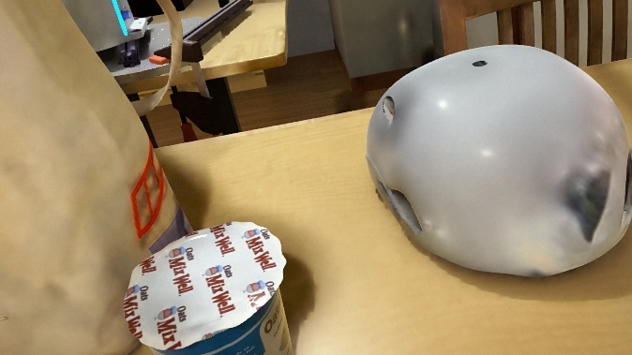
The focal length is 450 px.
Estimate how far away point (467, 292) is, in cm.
33.1
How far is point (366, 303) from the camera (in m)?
0.337
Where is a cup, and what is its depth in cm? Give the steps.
Position in the image: (181, 310)
Edges: (128, 327), (285, 315)
Apparent size = √((285 - 128)² + (327 - 315)²) = 157 px
True size ≈ 9.0 cm
Distance from the camera = focal length · true size / apparent size = 450 · 9.0 / 157 = 25.8 cm
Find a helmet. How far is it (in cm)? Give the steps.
Position in the image: (492, 131)
Edges: (379, 194), (628, 132)
Apparent size = √((628 - 379)² + (194 - 132)²) = 257 px
True size ≈ 20.3 cm
Distance from the camera = focal length · true size / apparent size = 450 · 20.3 / 257 = 35.5 cm
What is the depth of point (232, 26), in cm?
93.3
